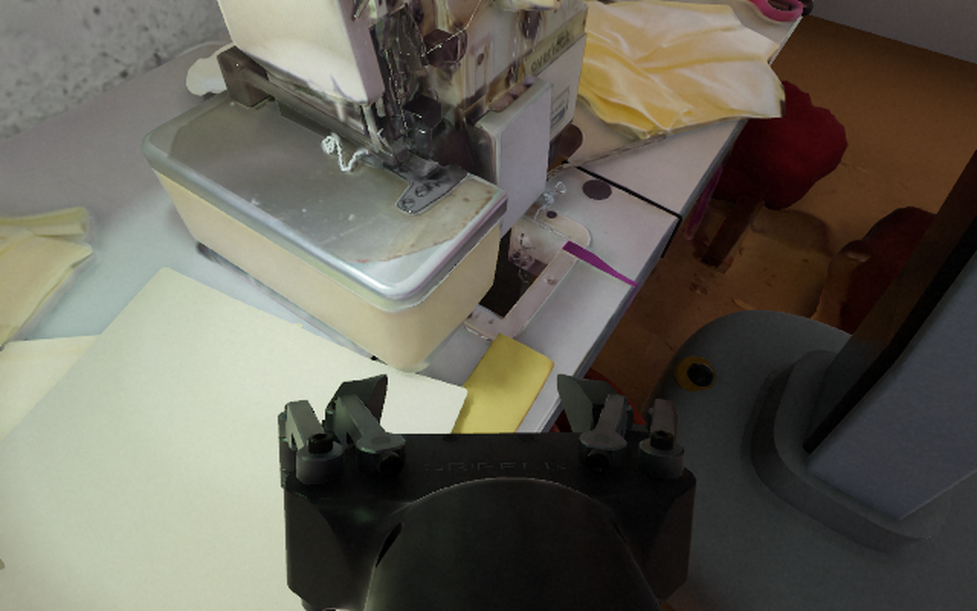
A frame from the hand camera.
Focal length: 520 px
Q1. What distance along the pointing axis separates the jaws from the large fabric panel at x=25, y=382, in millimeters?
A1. 105 millimeters ahead.

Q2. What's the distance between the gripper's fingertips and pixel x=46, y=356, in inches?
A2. The fingertips are 11.5 inches from pixel x=46, y=356.

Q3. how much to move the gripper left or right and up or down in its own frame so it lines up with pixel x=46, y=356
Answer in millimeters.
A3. The alignment correction needed for pixel x=46, y=356 in the tool frame is 268 millimeters to the left and 16 millimeters down.

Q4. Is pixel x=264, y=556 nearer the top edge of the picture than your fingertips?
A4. No.

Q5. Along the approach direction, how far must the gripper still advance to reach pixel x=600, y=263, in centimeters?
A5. About 17.8 centimeters.

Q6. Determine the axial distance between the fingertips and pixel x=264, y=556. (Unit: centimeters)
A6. Looks like 2.7 centimeters.

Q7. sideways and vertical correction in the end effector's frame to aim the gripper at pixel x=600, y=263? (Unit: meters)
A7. Go 0.108 meters to the right and 0.038 meters up.

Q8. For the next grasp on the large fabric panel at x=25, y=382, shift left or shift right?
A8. Hmm, left.

